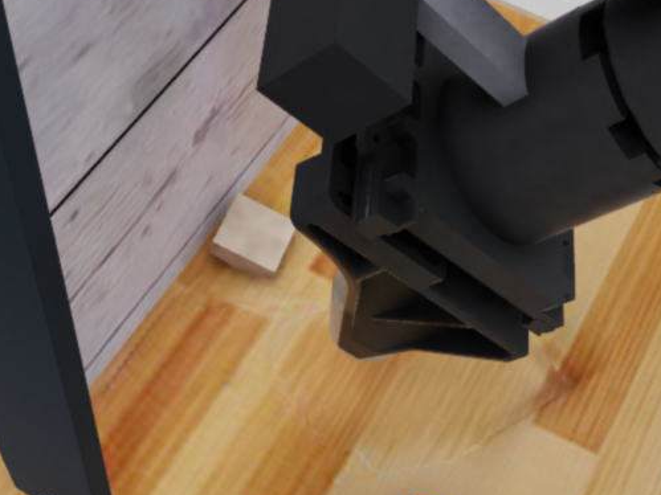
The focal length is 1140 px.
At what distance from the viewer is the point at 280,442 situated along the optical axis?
1.581 feet

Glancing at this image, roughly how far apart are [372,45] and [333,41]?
1.3cm

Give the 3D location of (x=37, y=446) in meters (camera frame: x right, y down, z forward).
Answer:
(-0.103, 0.070, 0.405)

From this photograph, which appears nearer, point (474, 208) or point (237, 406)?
point (474, 208)

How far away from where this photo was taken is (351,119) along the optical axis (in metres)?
0.265

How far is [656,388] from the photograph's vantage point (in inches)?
19.72

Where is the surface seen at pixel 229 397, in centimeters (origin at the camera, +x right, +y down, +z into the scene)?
(-4.3, 6.5, 49.2)

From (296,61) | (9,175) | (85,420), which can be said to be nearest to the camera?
(296,61)

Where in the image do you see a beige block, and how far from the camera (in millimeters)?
(252,233), 521 millimeters

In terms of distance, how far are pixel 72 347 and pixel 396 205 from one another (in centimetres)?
11.2

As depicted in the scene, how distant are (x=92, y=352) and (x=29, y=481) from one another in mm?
59

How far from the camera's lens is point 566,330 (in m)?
0.515

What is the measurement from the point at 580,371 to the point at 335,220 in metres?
0.232

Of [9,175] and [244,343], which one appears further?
[244,343]

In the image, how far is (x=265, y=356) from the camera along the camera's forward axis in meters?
0.504

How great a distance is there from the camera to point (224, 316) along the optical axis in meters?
0.514

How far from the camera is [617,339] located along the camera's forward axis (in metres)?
0.514

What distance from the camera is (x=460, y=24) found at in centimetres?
28.9
